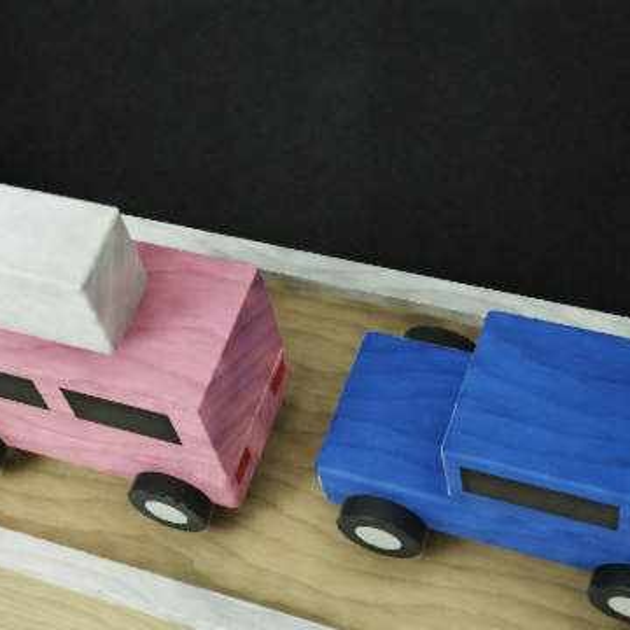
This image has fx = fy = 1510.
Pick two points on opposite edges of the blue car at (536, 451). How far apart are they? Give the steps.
Real size ≈ 3.8 cm
Endpoints: (509, 549), (572, 325)
Apparent size = √((572 - 509)² + (549 - 325)²) = 233 px
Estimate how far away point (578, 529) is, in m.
0.233
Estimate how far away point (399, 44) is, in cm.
38.8
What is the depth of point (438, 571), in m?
0.255
